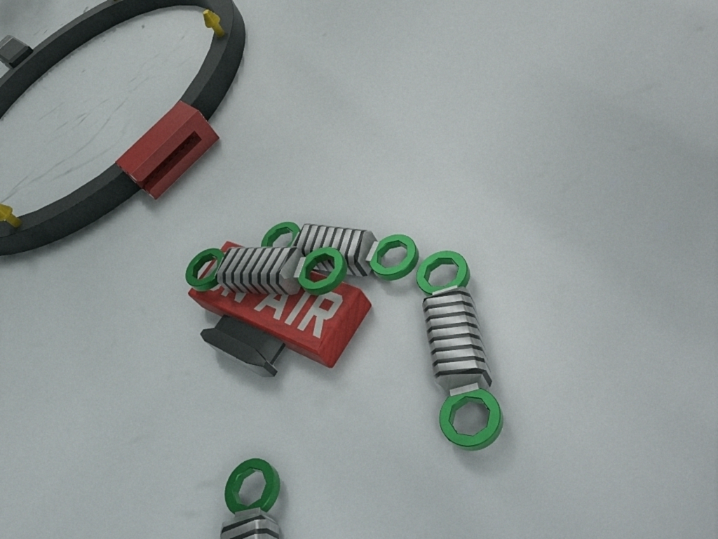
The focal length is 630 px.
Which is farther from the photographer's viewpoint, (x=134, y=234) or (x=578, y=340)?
(x=134, y=234)

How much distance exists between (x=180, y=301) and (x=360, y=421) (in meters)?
0.108

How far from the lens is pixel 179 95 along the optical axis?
0.375 metres

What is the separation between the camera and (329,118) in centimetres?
30.3

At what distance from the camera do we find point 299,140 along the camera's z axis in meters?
0.303

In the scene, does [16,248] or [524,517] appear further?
[16,248]

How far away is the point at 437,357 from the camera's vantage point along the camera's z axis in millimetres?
191

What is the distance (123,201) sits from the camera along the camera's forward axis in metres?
0.331

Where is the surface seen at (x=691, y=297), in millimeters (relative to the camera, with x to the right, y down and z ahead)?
(96, 8, 184)

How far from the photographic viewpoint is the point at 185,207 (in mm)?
309

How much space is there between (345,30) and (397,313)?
188 millimetres

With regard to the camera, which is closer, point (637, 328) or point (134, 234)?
point (637, 328)

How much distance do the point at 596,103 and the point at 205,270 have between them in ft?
0.543

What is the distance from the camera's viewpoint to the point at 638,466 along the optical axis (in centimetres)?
16.4

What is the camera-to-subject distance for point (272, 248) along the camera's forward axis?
9.08 inches

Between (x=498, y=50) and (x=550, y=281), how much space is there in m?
0.126

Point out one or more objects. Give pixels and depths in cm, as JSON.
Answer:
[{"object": "spring", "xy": [464, 384], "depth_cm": 18.6}, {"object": "ring", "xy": [69, 214], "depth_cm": 32.5}]

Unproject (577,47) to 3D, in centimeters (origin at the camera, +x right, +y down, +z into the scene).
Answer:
(9.0, -9.2, 26.2)
